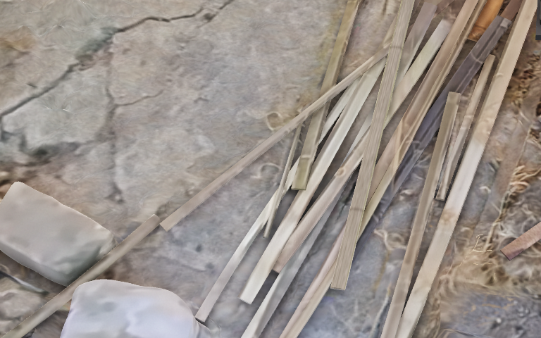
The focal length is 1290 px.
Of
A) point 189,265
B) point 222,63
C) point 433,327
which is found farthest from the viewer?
point 222,63

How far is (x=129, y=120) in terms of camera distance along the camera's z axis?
2.516m

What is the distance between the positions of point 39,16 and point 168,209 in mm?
562

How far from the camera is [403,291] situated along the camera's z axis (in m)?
2.207

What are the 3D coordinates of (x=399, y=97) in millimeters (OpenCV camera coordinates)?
(243, -135, 2429)

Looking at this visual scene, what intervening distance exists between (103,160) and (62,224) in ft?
0.618

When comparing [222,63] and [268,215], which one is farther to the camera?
[222,63]

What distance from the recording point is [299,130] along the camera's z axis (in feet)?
8.019

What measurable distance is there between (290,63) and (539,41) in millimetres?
490

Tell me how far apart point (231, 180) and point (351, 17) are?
428 mm

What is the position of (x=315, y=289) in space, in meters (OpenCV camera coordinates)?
(0.078, 0.210, 2.239)

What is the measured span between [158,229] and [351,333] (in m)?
0.417

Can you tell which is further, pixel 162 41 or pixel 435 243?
pixel 162 41

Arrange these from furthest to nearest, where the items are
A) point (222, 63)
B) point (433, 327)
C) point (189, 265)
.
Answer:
point (222, 63)
point (189, 265)
point (433, 327)

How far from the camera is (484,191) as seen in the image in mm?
2321

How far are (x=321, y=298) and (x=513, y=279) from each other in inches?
13.02

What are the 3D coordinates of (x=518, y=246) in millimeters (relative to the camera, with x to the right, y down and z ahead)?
(431, 134, 2231)

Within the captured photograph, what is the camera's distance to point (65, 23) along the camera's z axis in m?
2.642

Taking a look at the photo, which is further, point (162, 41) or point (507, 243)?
point (162, 41)

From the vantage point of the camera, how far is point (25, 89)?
2.565 metres

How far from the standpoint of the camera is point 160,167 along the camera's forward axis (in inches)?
96.26

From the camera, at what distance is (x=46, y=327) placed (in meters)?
2.247

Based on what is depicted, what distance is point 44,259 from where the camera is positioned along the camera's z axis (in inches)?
90.37
